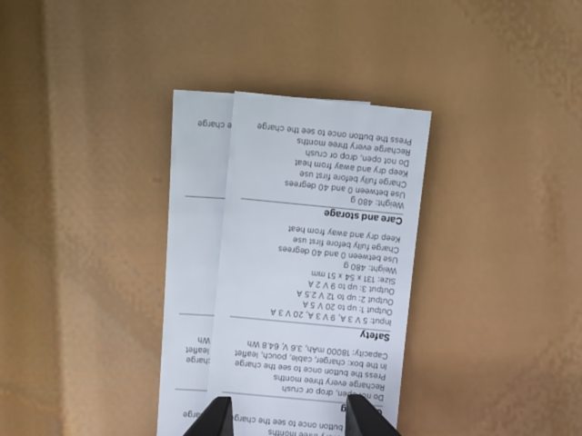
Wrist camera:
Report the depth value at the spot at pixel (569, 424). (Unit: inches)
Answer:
5.7 inches
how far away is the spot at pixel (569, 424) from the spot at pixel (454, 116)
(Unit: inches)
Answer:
3.3 inches
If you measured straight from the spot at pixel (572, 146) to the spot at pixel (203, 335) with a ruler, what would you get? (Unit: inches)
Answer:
4.1 inches
